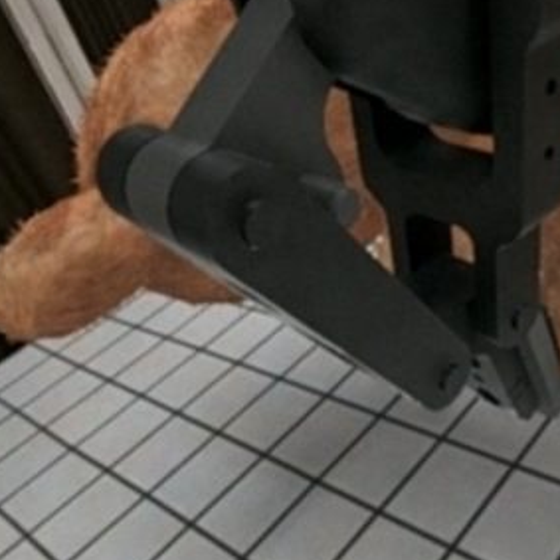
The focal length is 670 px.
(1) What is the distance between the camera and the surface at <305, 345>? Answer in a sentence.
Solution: From the lens, the surface at <305, 345> is about 40.2 centimeters away.
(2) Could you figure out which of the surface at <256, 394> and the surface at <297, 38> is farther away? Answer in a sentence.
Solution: Of the surface at <256, 394> and the surface at <297, 38>, the one sitting further away is the surface at <256, 394>.
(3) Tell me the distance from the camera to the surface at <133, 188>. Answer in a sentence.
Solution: Measured from the camera, the surface at <133, 188> is 7.9 centimeters away.
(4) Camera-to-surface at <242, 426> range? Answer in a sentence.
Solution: The surface at <242, 426> appears at a camera distance of 35.6 centimeters.
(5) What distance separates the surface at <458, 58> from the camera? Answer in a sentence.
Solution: The surface at <458, 58> lies at roughly 8.4 centimeters from the camera.
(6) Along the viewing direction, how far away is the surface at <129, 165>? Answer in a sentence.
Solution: The distance between the lens and the surface at <129, 165> is 8.0 centimeters.
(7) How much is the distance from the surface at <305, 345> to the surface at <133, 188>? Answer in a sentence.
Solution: A string stretched from the surface at <305, 345> to the surface at <133, 188> would measure 32.9 centimeters.
